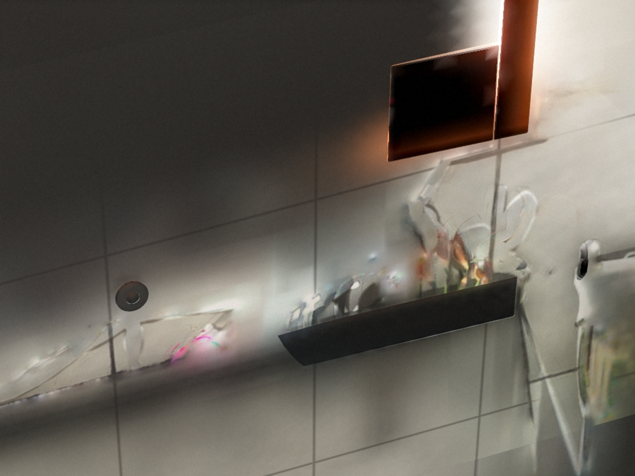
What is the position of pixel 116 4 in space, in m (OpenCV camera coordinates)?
(-0.259, -0.301, 3.119)

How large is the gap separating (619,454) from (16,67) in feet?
4.64

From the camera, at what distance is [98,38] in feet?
10.30

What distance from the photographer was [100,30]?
10.283ft

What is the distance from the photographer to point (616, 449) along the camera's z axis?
158.88 inches

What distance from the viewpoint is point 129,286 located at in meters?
3.40

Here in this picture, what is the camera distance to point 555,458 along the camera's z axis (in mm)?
3989

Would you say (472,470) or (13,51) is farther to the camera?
(472,470)

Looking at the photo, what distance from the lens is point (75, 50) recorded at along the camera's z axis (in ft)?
10.29

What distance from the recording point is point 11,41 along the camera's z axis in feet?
10.14

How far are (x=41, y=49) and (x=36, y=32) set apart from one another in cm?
2.8

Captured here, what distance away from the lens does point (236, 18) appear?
3.21 meters

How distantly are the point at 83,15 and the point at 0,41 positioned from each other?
0.365 feet

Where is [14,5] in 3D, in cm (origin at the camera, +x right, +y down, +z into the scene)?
(-38.3, -29.3, 306.1)

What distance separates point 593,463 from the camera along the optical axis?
13.232 feet

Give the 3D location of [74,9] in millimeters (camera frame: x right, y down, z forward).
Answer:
(-311, -292, 3099)

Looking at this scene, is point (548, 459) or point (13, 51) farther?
point (548, 459)

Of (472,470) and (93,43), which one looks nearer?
(93,43)

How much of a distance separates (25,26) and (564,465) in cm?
137.0

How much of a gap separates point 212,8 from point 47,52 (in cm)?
22.7

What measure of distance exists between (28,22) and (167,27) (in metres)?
0.19
